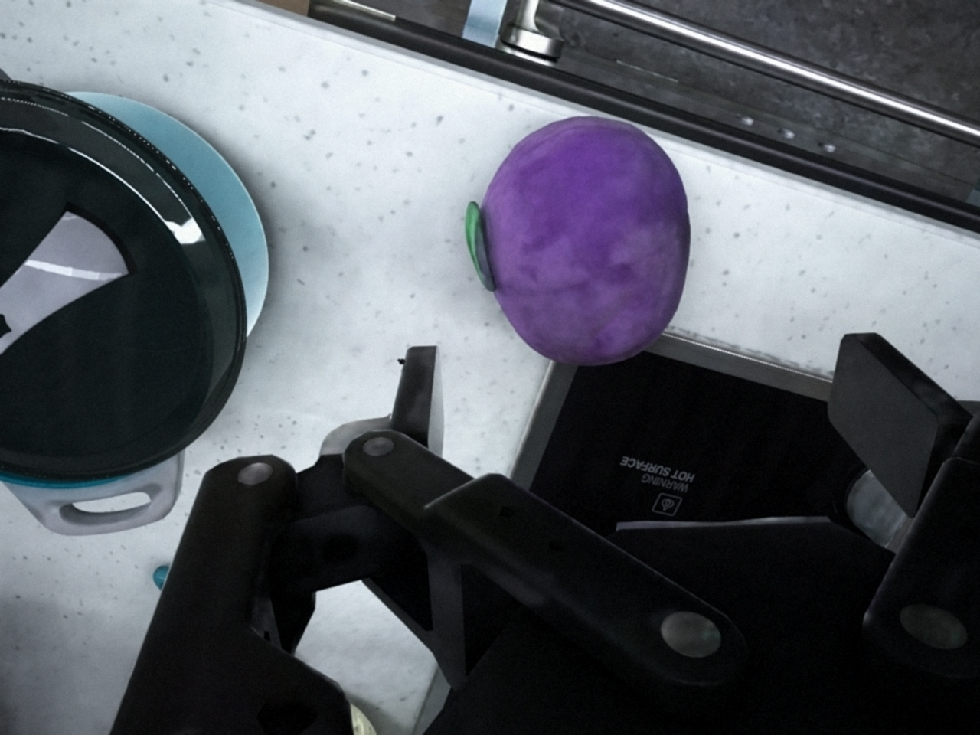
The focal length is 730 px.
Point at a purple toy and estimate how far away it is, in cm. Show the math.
Position in the image: (585, 197)
Opposite edges: (520, 140), (657, 338)
Span in the image = sqrt((657 - 520)**2 + (338 - 140)**2) = 241 px
Real span ~ 7.7 cm
Distance from the camera = focal length * real span / span in the image = 730 * 7.7 / 241 = 23.3 cm
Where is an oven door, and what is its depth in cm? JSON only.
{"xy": [865, 93], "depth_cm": 53.5}
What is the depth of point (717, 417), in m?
0.312
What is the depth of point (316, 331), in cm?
29.7
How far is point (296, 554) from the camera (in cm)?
11.2
